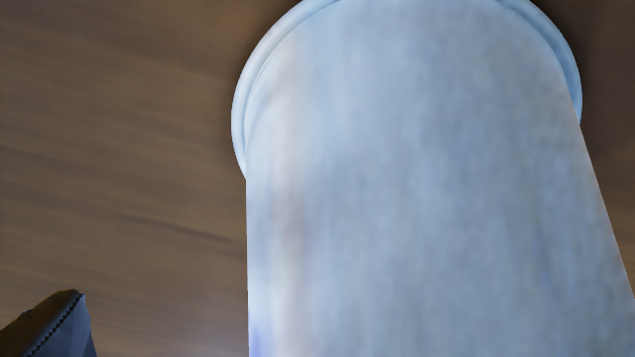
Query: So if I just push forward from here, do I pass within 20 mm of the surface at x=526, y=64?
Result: no
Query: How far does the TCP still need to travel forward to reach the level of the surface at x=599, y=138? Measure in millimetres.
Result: 50 mm
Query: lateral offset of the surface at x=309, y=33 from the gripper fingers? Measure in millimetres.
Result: 14 mm to the left
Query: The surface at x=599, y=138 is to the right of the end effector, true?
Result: yes
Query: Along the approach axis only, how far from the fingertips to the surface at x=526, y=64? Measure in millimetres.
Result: 27 mm
